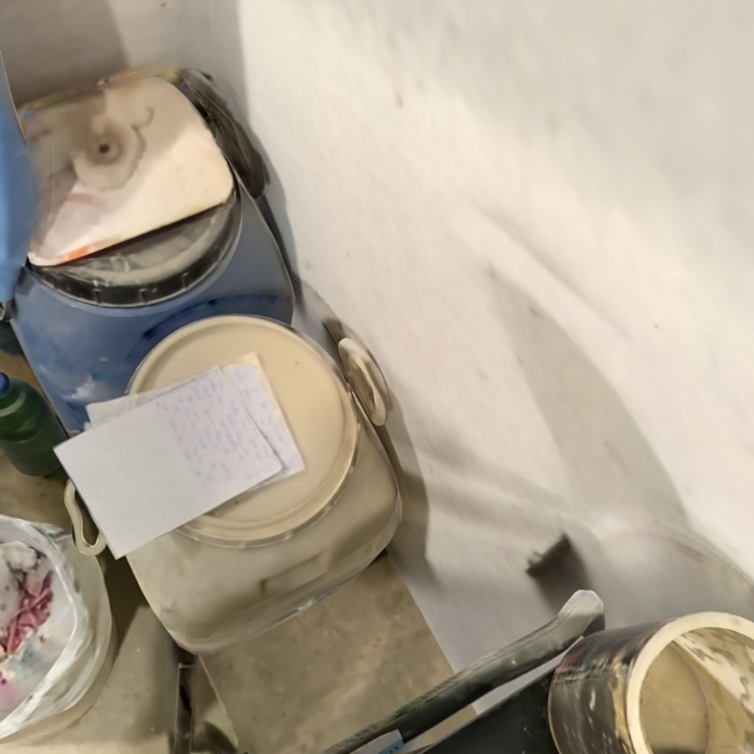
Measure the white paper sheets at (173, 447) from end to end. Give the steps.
True size ~ 22.9 cm
Endpoints: (78, 493), (274, 400)
Apparent size = sqrt((274 - 78)**2 + (493 - 400)**2) = 217 px
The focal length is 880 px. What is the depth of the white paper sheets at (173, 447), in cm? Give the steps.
Depth = focal length * true size / apparent size = 880 * 22.9 / 217 = 92.9 cm
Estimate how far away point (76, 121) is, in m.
1.03
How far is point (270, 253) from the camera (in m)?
1.15
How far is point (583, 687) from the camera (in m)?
0.58
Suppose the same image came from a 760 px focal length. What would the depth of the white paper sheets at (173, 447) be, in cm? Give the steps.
Depth = focal length * true size / apparent size = 760 * 22.9 / 217 = 80.2 cm
